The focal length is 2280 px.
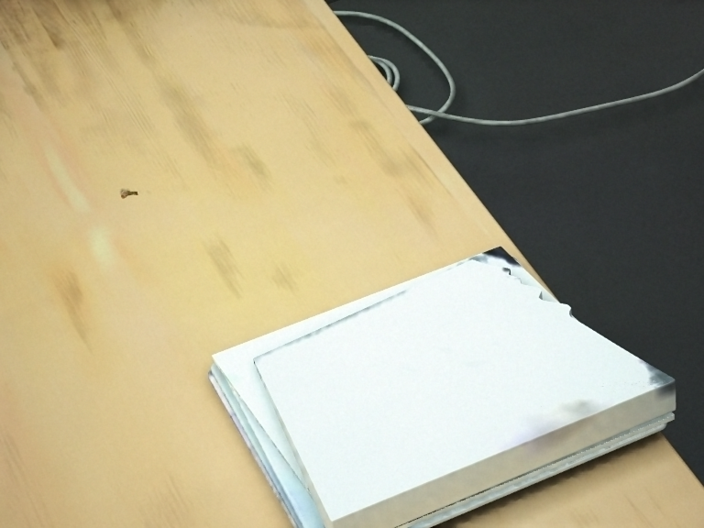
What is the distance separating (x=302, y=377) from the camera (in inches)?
82.98

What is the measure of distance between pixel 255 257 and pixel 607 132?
1.799 metres

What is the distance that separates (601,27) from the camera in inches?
167.12

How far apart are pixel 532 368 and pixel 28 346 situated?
51.5cm

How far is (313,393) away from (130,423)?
0.620 ft

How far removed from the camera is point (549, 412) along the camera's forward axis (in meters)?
2.009

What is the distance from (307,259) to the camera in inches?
90.58

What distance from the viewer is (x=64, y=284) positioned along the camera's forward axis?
2.310 m

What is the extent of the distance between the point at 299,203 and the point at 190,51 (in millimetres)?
314

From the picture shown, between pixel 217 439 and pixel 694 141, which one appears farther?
pixel 694 141

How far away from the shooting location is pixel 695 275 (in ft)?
12.182

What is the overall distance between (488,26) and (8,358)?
219.8 cm

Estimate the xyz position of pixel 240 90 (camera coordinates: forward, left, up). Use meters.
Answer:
(2.527, 0.124, 0.193)

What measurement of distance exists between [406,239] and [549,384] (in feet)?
1.057

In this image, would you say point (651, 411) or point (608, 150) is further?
point (608, 150)

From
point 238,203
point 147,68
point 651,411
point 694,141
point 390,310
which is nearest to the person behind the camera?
point 651,411

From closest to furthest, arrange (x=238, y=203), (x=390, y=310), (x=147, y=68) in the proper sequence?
(x=390, y=310) < (x=238, y=203) < (x=147, y=68)

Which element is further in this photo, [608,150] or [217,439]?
[608,150]

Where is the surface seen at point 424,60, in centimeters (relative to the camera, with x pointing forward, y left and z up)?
(421.9, -13.5, 37.6)

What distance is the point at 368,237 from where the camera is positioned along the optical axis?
7.601ft

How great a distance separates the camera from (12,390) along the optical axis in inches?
86.62

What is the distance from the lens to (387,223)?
2.331 meters

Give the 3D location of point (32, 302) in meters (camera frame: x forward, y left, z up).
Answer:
(2.294, 0.322, -0.039)
